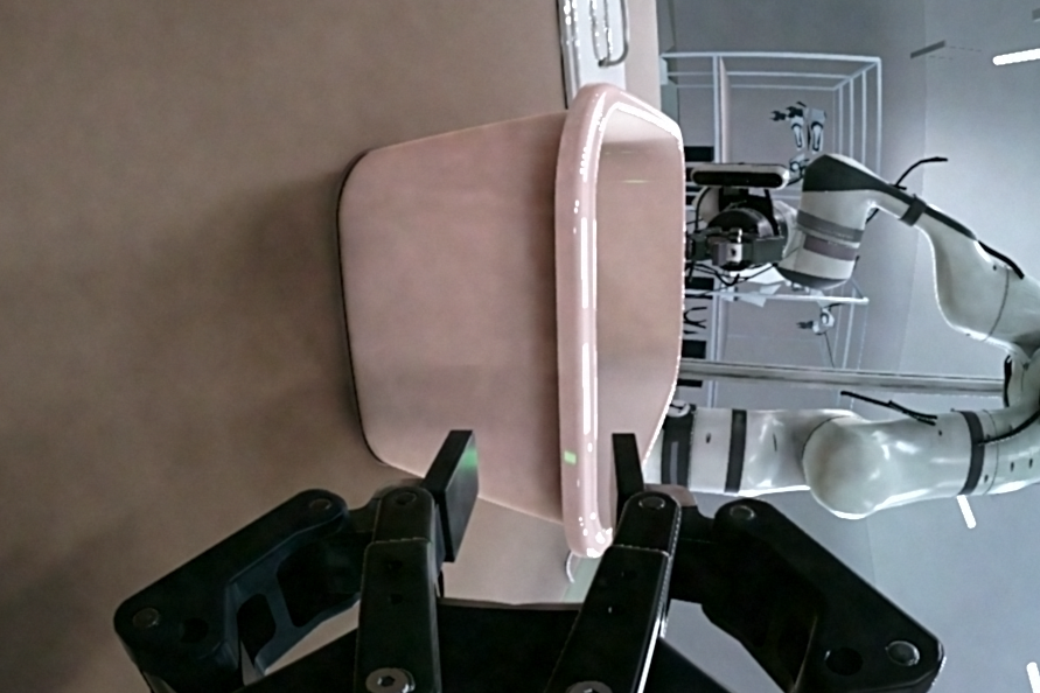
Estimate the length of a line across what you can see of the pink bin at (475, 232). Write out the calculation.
Physical span ≈ 18.5 cm
Edge pixels: (508, 120), (508, 507)
Span in the image = 507 - 120 = 387 px
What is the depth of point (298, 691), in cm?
6.0
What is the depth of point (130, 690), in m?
0.140
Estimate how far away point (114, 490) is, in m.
0.152
